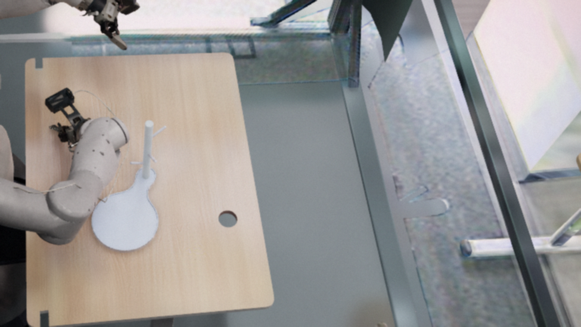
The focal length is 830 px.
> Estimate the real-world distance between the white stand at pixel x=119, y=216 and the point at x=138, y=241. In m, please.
approx. 0.09 meters
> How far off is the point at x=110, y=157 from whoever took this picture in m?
approx. 1.94 meters
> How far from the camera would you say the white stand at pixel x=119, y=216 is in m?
approx. 2.13 meters
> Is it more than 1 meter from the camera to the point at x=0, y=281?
yes
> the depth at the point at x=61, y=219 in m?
approx. 1.72 meters
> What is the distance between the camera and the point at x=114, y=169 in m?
approx. 1.96 meters
